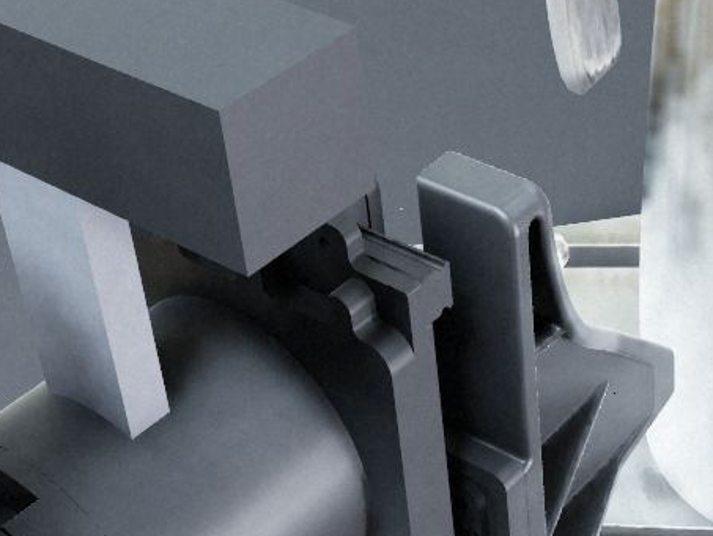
**Question:** How much distance separates the camera from the surface at (529,394)?
**Answer:** Approx. 30 cm.

**Question:** How far away from the viewer does the surface at (268,221) sit?
**Answer:** Approx. 24 cm.

**Question:** Distance between the surface at (482,109) and the surface at (268,221) please
**Answer:** Approx. 45 cm.

**Question:** In three-dimensional space, how far apart are the surface at (690,300) and the surface at (41,467)?
**Answer:** Approx. 22 cm.

**Question:** Camera distance of the surface at (690,300)?
**Answer:** Approx. 46 cm.

